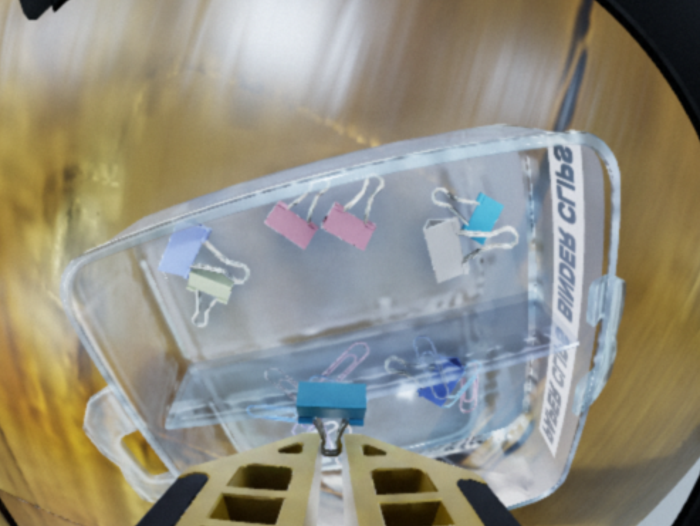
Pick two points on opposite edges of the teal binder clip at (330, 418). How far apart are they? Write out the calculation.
Actual size ~ 1.5 cm
Endpoints: (298, 418), (363, 420)
Apparent size = sqrt((363 - 298)**2 + (420 - 418)**2) = 65 px
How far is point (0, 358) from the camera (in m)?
0.155
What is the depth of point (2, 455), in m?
0.198
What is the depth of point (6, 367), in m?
0.157
